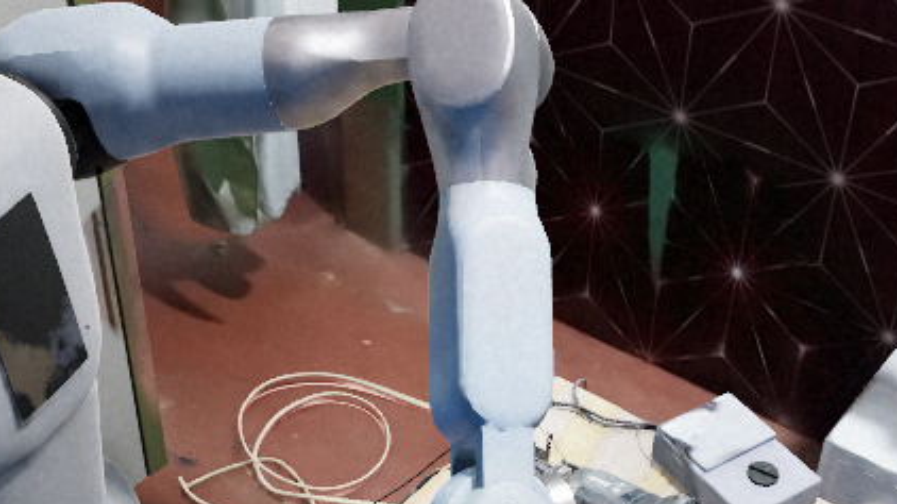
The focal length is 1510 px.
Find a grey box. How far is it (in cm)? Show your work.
Pixel: (751, 456)
Opposite edges: (700, 503), (771, 428)
Size in pixels = √((771 − 700)² + (503 − 428)²) = 103 px
Physical size ≈ 11.4 cm
Depth = focal length × physical size / size in pixels = 1510 × 11.4 / 103 = 167.1 cm
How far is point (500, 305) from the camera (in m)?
1.052
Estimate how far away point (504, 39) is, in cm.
106.6
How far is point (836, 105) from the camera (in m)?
2.047
